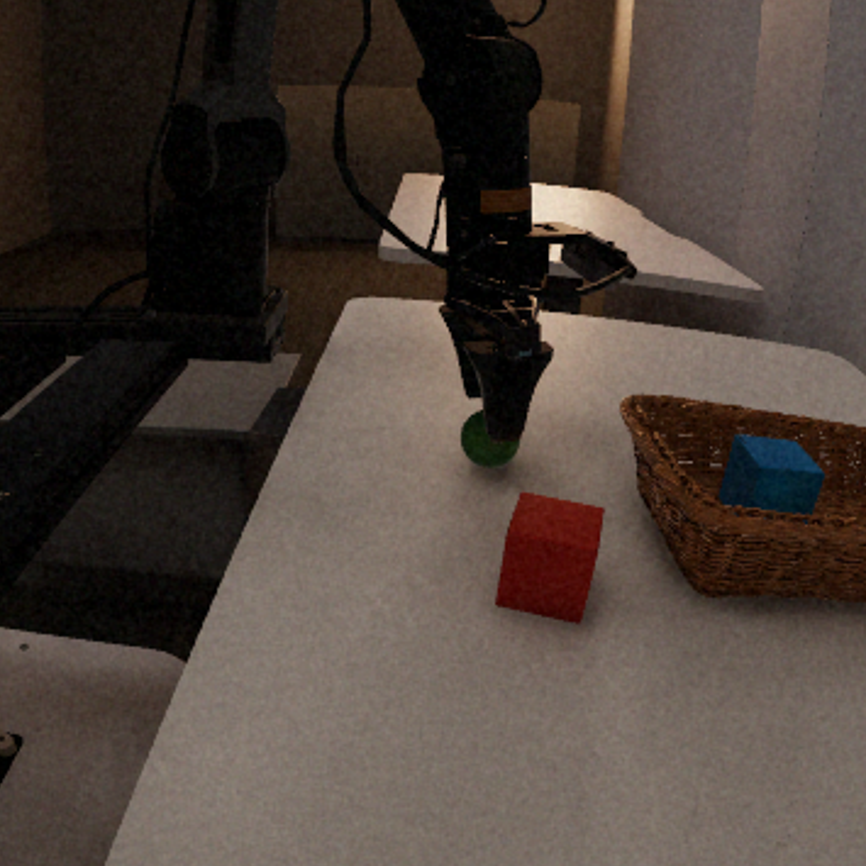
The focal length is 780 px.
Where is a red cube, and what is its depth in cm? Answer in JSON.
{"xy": [530, 574], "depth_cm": 41.1}
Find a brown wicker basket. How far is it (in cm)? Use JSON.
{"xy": [857, 554], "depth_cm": 40.3}
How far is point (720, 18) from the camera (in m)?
1.383
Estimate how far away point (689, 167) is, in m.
1.694
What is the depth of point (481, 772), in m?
0.325
